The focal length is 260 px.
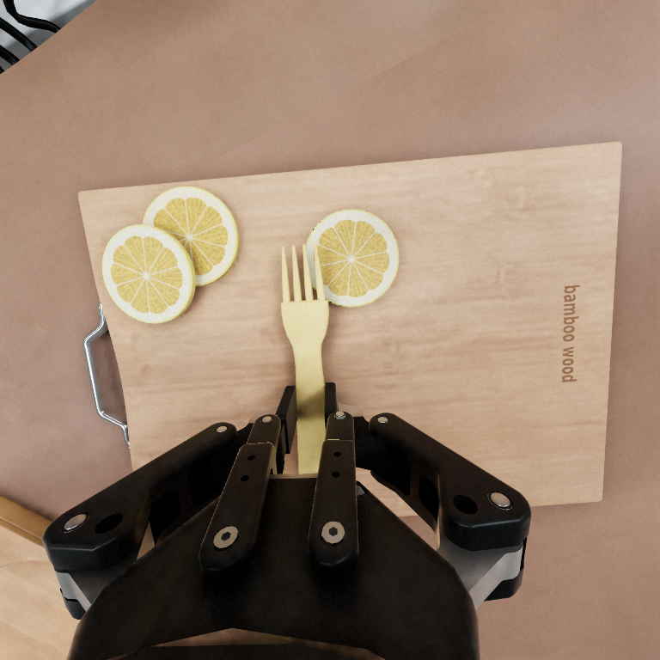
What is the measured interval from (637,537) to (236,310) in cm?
35.5

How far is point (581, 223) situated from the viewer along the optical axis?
15.7 cm

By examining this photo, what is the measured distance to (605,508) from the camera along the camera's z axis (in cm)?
20.2

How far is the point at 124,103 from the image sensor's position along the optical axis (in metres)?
0.165

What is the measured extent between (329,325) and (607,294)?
0.177 meters

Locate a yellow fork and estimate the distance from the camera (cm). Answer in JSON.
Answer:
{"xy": [306, 350], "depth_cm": 15.1}

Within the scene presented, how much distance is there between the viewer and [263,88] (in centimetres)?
16.4

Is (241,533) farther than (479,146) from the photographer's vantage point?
No

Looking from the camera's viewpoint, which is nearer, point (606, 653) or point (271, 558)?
point (271, 558)

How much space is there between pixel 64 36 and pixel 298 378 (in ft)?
0.831

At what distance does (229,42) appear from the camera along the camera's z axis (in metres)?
0.160

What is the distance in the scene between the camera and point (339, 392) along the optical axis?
0.171 metres

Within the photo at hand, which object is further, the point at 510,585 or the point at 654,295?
the point at 654,295

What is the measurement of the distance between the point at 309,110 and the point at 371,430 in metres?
0.195

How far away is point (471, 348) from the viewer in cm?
16.7

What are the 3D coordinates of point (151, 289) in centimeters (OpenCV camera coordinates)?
(-10.8, -2.5, 15.5)

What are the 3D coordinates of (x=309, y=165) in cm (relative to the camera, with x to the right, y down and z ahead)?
(-1.3, -10.9, 17.0)

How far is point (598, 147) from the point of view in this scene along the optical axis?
0.151 metres
